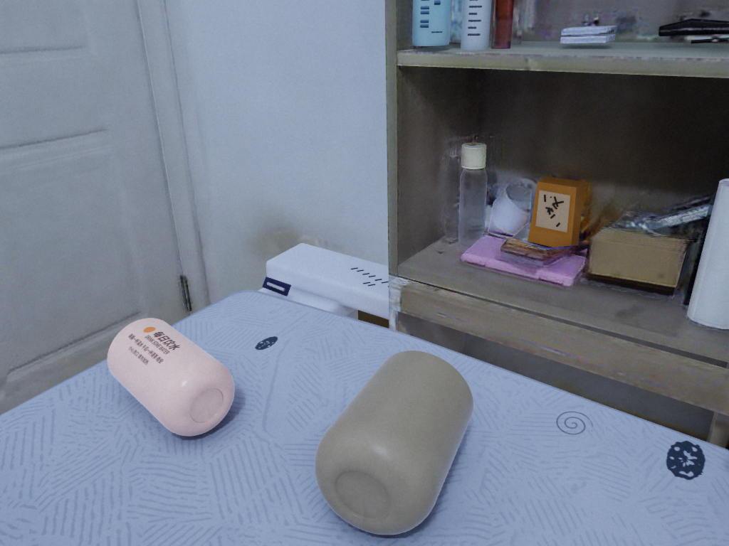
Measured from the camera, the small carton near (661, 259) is 0.780 m away.
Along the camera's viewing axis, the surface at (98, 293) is 1.501 m out.
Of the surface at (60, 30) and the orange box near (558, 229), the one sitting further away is the surface at (60, 30).
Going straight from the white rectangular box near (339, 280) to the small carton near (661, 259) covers 0.548 m.
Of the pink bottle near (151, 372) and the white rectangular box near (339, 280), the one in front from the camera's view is the pink bottle.
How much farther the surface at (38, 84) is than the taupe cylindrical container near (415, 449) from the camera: 0.930 m.
